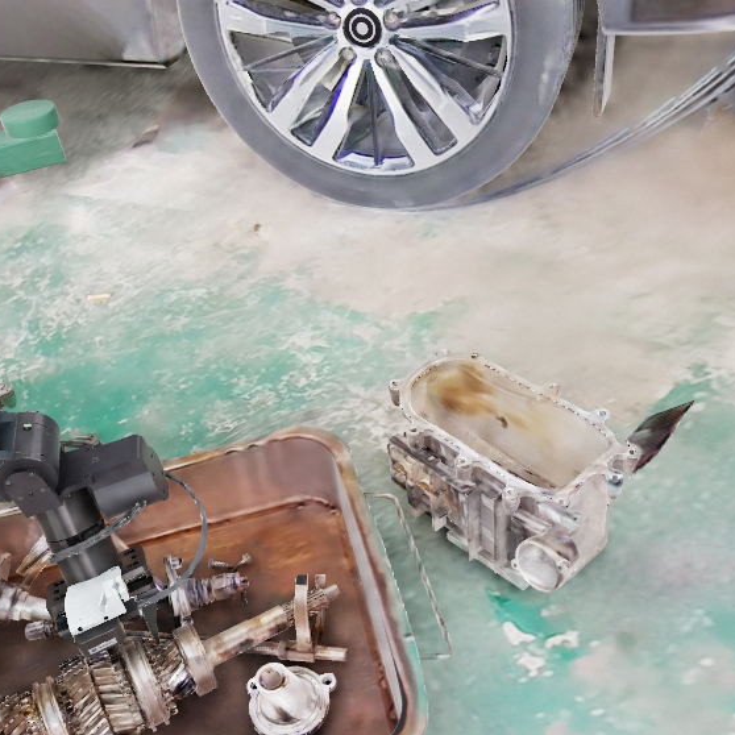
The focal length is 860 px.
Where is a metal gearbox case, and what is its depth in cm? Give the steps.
Position in the image: (486, 486)
Endpoints: (501, 575), (543, 386)
Apparent size = √((543 - 501)² + (575 - 386)²) = 194 px
Physical size ≈ 21.6 cm
Distance from the camera = focal length × physical size / apparent size = 860 × 21.6 / 194 = 95.8 cm
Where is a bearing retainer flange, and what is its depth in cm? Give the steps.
Position in the image: (300, 696)
Endpoints: (250, 699), (326, 716)
Apparent size = √((326 - 250)² + (716 - 699)²) = 78 px
Physical size ≈ 8.0 cm
Distance from the camera = focal length × physical size / apparent size = 860 × 8.0 / 78 = 88.2 cm
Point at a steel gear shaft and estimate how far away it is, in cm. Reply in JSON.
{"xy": [102, 721], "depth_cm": 78.2}
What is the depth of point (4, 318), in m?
1.450
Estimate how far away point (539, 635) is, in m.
0.906
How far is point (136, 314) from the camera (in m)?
1.429
